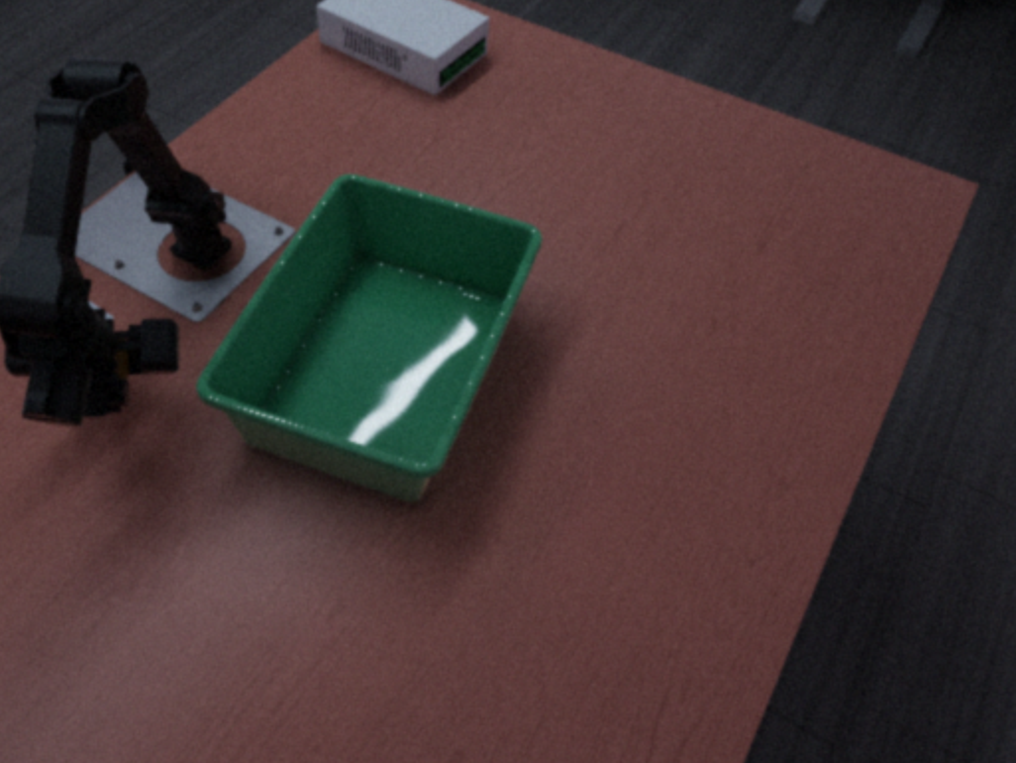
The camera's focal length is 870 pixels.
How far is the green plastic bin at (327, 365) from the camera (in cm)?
109.1
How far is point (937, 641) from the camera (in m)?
1.723
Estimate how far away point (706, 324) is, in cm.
121.7
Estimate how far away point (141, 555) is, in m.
0.997
